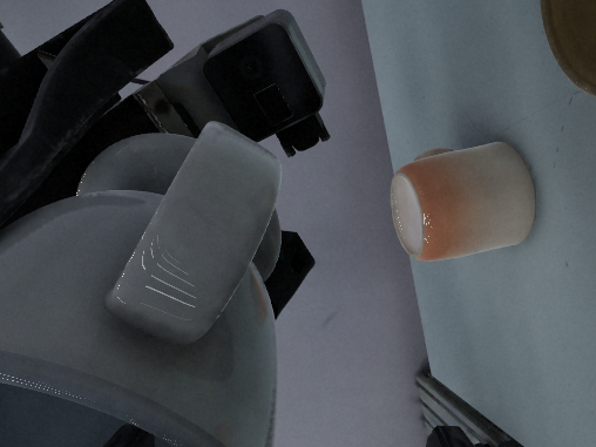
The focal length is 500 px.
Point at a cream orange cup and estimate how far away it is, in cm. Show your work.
Position in the image: (449, 202)
Edge pixels: (390, 212), (534, 188)
Apparent span = sqrt((534 - 390)**2 + (212 - 188)**2) = 146 px
Real span ~ 11.8 cm
Depth = focal length * real span / apparent span = 500 * 11.8 / 146 = 40.4 cm
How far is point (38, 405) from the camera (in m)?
0.131
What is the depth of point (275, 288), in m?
0.204
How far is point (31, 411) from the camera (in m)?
0.129
